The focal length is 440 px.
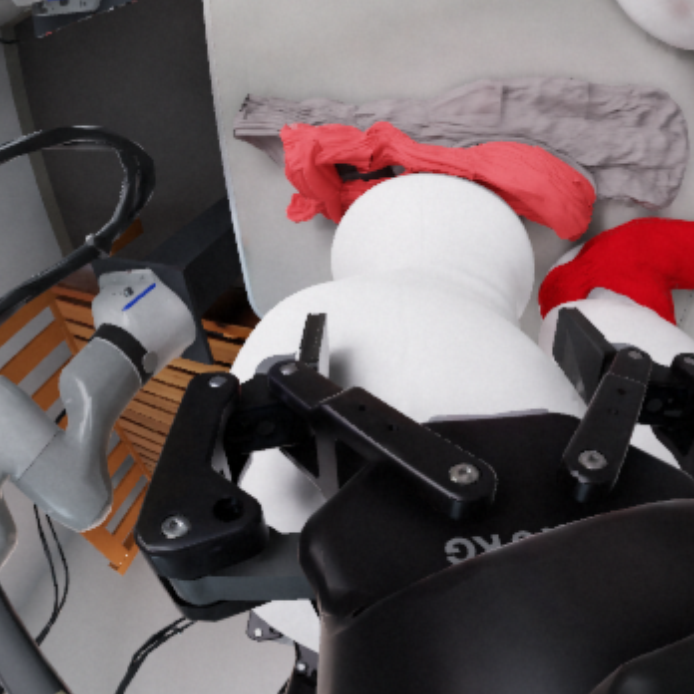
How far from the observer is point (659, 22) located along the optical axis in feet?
0.77

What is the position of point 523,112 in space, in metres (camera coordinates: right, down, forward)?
(0.165, -0.216, 0.348)

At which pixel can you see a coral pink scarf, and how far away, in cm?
(529, 184), 31.7 cm

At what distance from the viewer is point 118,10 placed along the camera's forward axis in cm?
103.6

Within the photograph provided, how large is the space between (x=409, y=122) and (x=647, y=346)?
0.975 feet

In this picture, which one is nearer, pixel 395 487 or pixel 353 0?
pixel 395 487

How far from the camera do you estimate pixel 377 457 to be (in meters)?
0.08

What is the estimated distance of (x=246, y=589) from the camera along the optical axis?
0.07 metres

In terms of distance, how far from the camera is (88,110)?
1332 mm

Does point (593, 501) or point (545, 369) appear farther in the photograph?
point (545, 369)

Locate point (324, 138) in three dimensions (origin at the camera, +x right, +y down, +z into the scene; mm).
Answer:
(-23, -189, 372)

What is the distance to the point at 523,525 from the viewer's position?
0.229 feet

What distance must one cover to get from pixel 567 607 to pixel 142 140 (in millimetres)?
1688

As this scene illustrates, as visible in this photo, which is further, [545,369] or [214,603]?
[545,369]

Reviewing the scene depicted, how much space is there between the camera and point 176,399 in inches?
52.98

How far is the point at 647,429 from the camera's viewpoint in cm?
25.2

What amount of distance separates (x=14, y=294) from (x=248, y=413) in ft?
0.21

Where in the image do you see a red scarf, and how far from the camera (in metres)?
(627,260), 0.368 metres

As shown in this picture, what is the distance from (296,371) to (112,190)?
182.0cm
